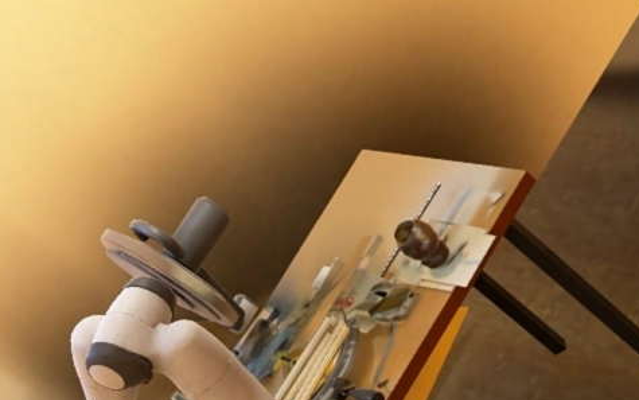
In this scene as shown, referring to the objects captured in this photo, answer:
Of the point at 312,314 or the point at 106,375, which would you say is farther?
the point at 312,314

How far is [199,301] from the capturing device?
329.3 centimetres

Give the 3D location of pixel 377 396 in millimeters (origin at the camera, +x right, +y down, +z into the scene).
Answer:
(117, 397, 3240)

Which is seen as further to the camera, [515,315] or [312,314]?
[515,315]

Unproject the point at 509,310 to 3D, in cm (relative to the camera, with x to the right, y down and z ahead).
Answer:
(49.0, 28.5, 416.0)

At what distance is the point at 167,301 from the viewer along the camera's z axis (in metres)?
2.808

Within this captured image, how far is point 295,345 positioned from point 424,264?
0.333 meters

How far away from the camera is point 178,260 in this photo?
3379 millimetres

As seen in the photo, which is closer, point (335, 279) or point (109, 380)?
point (109, 380)

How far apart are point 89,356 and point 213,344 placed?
0.702ft

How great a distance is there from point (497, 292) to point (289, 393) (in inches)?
35.08

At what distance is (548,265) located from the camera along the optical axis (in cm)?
360.6

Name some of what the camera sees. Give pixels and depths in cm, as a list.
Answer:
- dark brown rounded vessel (420, 249): 339.3 cm

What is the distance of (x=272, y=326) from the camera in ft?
11.935

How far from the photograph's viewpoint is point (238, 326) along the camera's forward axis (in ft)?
11.974

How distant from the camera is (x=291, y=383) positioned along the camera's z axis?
11.237ft

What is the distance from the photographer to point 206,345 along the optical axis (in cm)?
274.8

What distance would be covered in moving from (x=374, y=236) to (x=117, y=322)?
0.911 metres
